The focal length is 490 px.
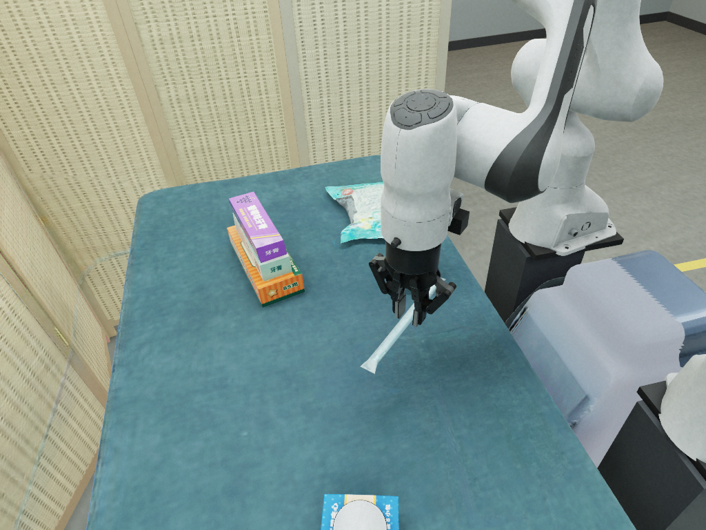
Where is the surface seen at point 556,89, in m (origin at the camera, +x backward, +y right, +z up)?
(-0.534, 0.222, 0.192)

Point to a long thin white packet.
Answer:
(402, 322)

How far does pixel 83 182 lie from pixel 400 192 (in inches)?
55.70

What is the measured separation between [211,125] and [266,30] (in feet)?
1.145

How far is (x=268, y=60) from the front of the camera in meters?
1.460

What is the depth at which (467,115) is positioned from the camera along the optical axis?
22.80 inches

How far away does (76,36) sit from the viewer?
1355 mm

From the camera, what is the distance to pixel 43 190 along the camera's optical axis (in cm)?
160.0

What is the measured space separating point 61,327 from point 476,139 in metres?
1.298

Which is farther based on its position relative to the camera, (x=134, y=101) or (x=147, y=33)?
(x=134, y=101)

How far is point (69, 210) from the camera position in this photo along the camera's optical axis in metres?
1.650

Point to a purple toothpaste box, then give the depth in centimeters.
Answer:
(250, 223), 93.7 centimeters

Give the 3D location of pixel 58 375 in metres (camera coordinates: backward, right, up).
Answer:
(-1.341, -0.809, -0.304)

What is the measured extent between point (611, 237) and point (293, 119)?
1.013 metres

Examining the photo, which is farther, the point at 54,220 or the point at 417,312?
the point at 54,220

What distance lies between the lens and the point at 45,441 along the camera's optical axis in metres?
1.297

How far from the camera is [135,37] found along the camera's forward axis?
4.503 feet

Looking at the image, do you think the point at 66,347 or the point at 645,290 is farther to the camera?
the point at 66,347

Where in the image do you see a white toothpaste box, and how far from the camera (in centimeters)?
[283,263], 92.5 centimeters

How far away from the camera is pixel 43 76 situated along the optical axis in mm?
1411
